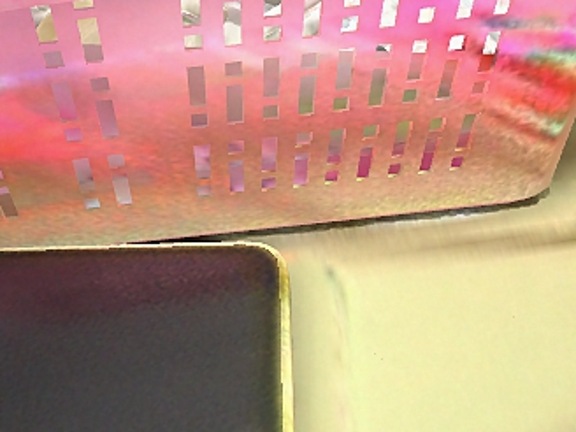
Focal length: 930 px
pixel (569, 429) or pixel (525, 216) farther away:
Pixel (525, 216)
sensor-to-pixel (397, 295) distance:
27.4 cm
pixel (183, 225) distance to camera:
28.4 cm
